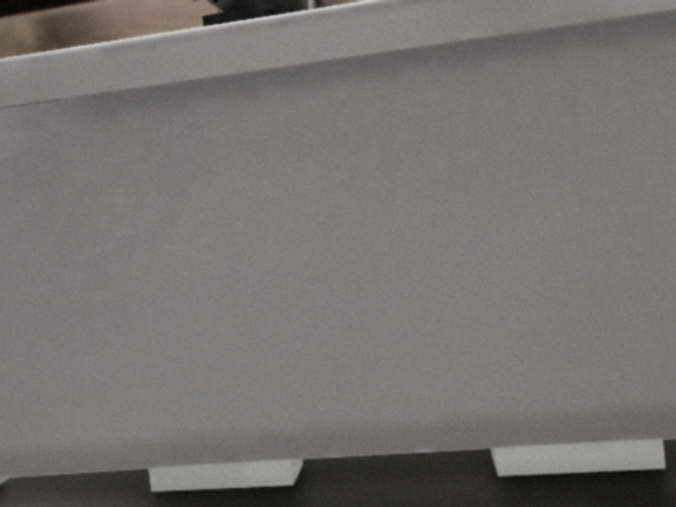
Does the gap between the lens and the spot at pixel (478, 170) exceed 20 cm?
No.
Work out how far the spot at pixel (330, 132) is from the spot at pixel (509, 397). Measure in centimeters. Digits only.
8.1
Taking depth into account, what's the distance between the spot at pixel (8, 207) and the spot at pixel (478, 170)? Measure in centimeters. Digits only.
12.8
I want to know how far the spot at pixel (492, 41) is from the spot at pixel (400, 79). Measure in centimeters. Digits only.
2.4
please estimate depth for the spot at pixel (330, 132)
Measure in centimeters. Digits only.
16.4
